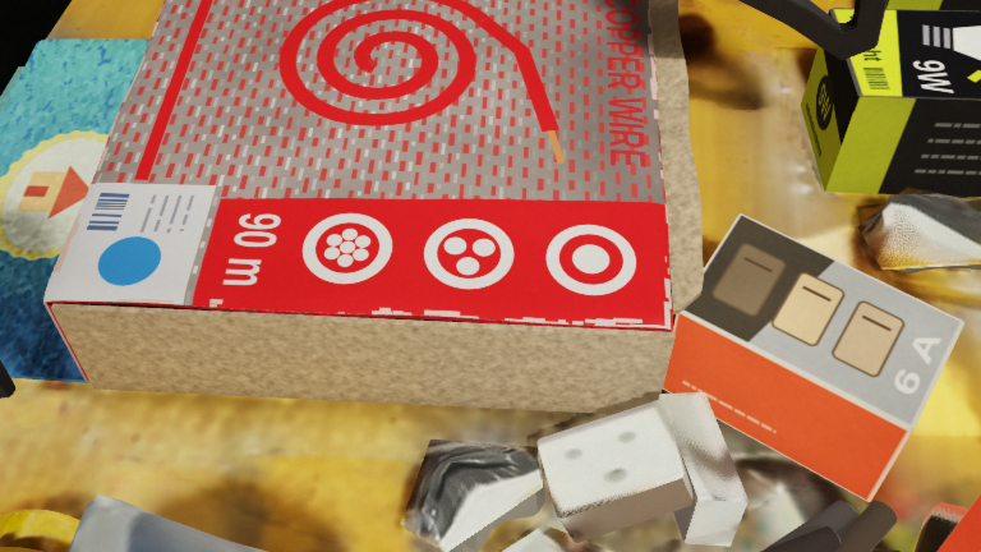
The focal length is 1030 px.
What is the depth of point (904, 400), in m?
0.338
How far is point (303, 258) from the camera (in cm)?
37.0
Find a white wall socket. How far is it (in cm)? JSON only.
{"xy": [701, 482], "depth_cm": 33.8}
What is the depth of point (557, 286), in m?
0.364
